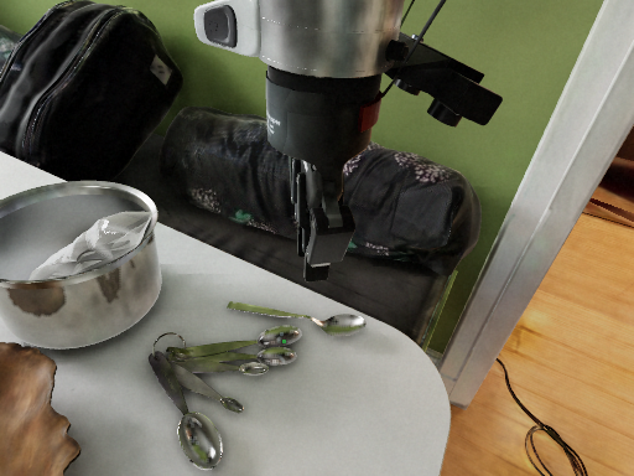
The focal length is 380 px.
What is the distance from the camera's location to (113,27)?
94.2cm

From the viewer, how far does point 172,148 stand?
1035mm

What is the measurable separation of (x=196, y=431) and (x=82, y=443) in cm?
9.2

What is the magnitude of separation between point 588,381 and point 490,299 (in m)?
0.693

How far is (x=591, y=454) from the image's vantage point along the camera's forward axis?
1107mm

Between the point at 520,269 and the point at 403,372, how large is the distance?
614 mm

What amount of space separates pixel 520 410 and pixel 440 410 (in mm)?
1042

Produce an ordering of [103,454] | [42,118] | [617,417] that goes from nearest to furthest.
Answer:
1. [103,454]
2. [42,118]
3. [617,417]

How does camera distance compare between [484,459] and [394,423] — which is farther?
[484,459]

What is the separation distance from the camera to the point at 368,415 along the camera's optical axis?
362 millimetres

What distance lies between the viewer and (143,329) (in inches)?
16.44

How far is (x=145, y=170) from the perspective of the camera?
1137 millimetres

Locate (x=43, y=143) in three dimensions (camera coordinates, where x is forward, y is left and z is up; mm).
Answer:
(849, 605, 210)

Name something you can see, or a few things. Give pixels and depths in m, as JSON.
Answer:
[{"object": "silver measuring spoons", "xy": [193, 439], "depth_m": 0.327}, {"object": "spoon", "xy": [346, 322], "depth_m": 0.442}]

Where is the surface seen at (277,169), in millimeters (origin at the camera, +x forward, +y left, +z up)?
(909, 93, 163)

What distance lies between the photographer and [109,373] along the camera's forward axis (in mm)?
372

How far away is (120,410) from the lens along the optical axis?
34.3 cm

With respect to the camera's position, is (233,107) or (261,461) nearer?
(261,461)
